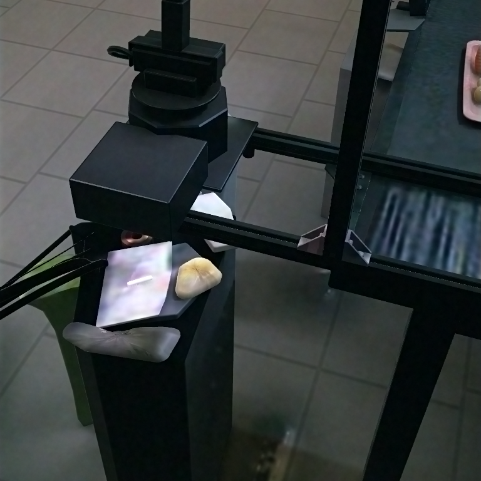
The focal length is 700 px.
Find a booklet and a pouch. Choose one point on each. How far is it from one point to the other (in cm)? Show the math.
Booklet: at (144, 297), depth ~ 89.4 cm
Pouch: at (107, 342), depth ~ 84.3 cm
Offset across the image ~ 6.4 cm
Depth offset = 89.4 - 84.3 = 5.1 cm
Straight-line distance = sqrt(offset across the image**2 + depth offset**2) = sqrt(6.4**2 + 5.1**2) = 8.2 cm
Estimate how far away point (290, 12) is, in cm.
277.3
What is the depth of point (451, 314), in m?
0.707
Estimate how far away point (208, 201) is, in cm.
101.4
